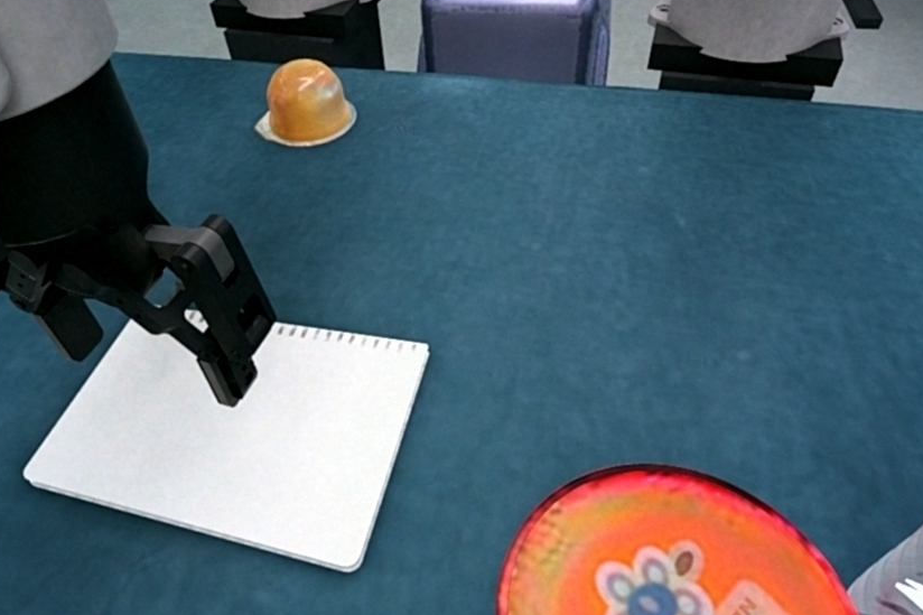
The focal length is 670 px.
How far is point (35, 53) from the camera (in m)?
0.188
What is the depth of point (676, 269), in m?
0.479
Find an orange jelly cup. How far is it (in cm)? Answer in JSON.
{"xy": [299, 102], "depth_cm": 59.2}
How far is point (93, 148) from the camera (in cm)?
22.1
